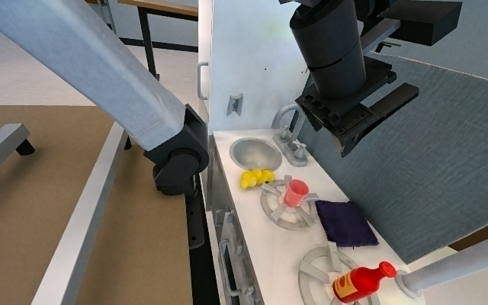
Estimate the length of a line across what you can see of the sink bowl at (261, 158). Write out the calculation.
Actual size ~ 16.0 cm
Edges: (229, 151), (281, 159)
Size in pixels = sqrt((281 - 229)**2 + (159 - 151)**2) = 53 px
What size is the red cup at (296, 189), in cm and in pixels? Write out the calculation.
Actual size ~ 6.1 cm
Edges: (285, 202), (303, 182)
Size in pixels = sqrt((303 - 285)**2 + (202 - 182)**2) = 27 px
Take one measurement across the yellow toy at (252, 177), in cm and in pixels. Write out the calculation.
Actual size ~ 7.9 cm
Edges: (241, 181), (271, 172)
Size in pixels = sqrt((271 - 241)**2 + (181 - 172)**2) = 31 px
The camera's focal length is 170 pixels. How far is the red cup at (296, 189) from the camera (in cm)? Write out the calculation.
Distance = focal length * actual size / size in pixels = 170 * 6.1 / 27 = 38.4 cm
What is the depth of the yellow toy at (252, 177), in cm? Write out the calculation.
Distance = focal length * actual size / size in pixels = 170 * 7.9 / 31 = 43.3 cm
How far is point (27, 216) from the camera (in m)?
0.214
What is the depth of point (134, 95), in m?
0.168
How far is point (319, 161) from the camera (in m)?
0.540
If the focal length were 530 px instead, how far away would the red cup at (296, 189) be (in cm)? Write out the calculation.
Distance = focal length * actual size / size in pixels = 530 * 6.1 / 27 = 119.7 cm
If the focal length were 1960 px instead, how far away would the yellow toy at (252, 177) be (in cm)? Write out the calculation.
Distance = focal length * actual size / size in pixels = 1960 * 7.9 / 31 = 499.5 cm
